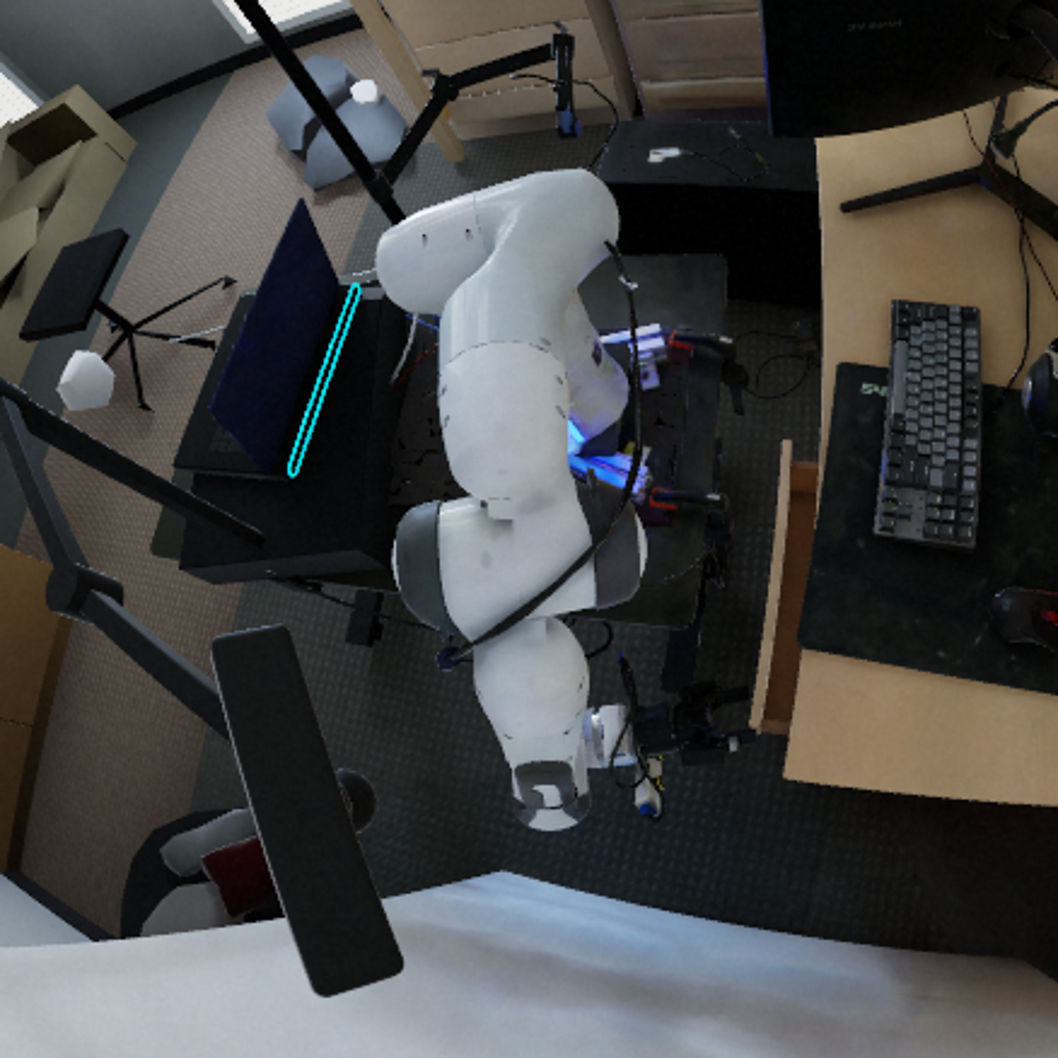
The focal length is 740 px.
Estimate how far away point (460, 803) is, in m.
1.69
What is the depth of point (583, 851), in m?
1.54
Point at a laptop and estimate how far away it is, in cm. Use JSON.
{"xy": [245, 416], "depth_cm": 98.7}
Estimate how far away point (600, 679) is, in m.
1.67
